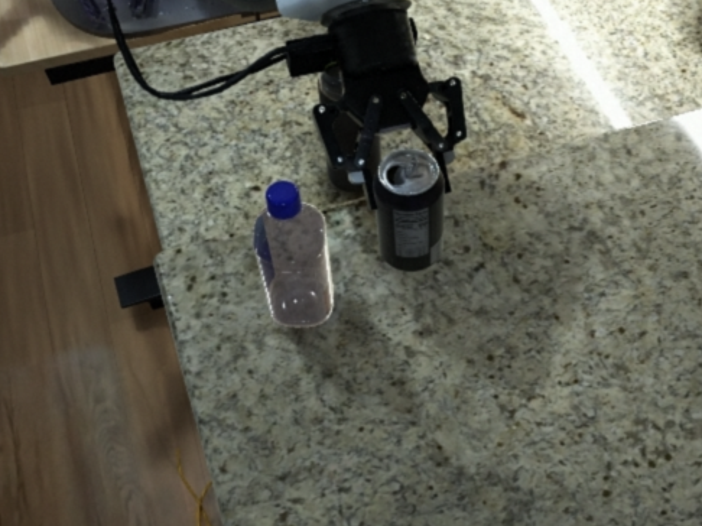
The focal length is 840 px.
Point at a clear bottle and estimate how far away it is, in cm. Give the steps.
Position in the image: (293, 250)
Endpoints: (260, 269), (329, 261)
Apparent span = sqrt((329 - 260)^2 + (269 - 261)^2) = 69 px
Physical span ≈ 6.5 cm
Depth = focal length * physical span / apparent span = 840 * 6.5 / 69 = 79.1 cm
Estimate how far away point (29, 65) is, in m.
1.30
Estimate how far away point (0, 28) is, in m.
1.32
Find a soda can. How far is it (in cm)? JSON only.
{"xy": [397, 182], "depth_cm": 76.8}
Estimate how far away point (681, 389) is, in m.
0.84
